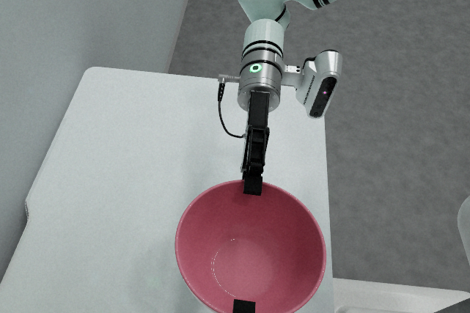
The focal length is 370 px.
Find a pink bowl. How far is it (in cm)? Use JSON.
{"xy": [282, 232], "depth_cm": 41.1}
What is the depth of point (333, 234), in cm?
149.3
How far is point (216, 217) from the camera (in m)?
0.418
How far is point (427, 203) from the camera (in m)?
1.569
